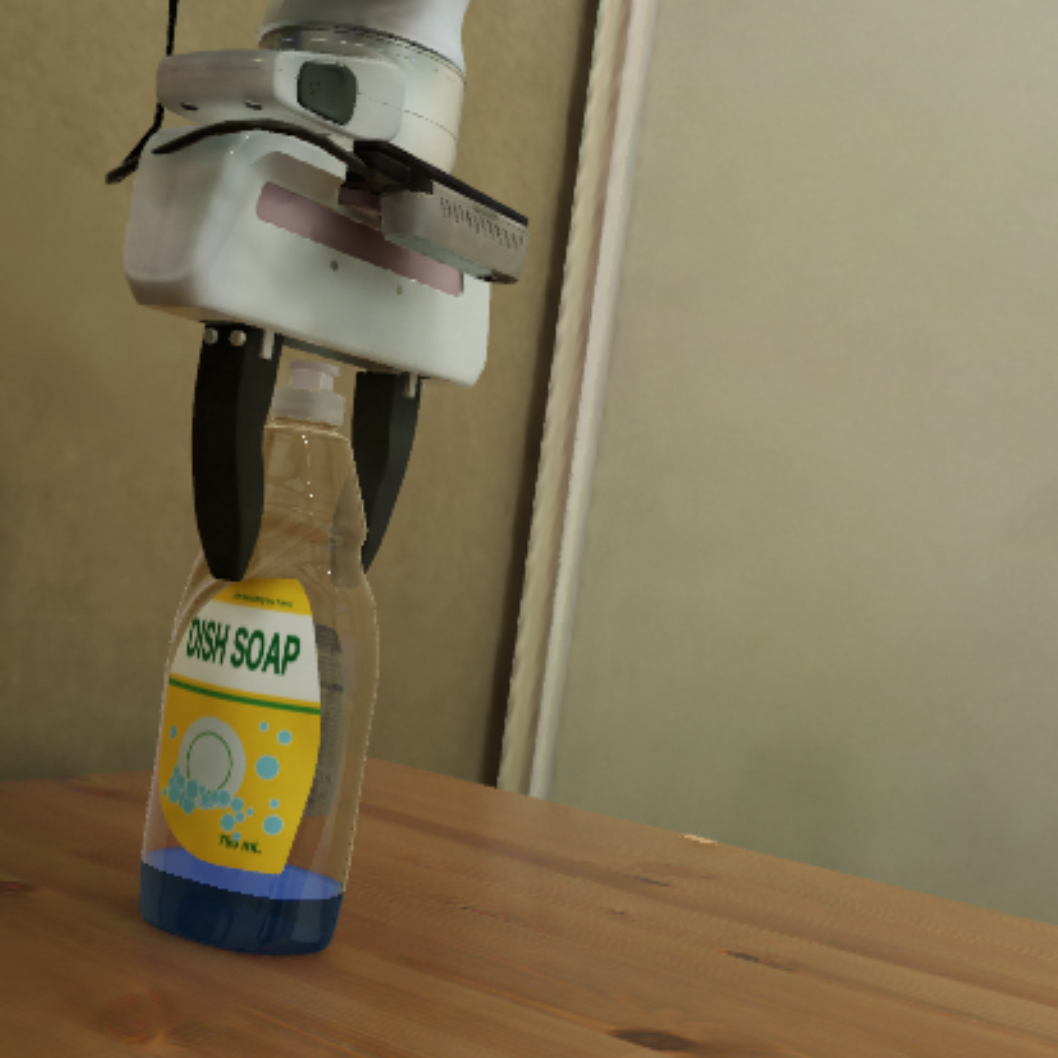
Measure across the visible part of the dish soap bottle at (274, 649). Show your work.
Real size ~ 21.8 cm
Opposite edges: (232, 950), (307, 420)
Apparent size = sqrt((307 - 232)**2 + (950 - 420)**2) = 535 px
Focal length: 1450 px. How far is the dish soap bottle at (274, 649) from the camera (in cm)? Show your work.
Depth = focal length * real size / apparent size = 1450 * 21.8 / 535 = 59.1 cm
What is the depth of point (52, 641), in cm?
93.3
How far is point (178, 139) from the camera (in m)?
0.539
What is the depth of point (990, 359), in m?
1.173
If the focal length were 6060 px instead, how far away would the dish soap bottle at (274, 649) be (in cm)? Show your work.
Depth = focal length * real size / apparent size = 6060 * 21.8 / 535 = 246.9 cm
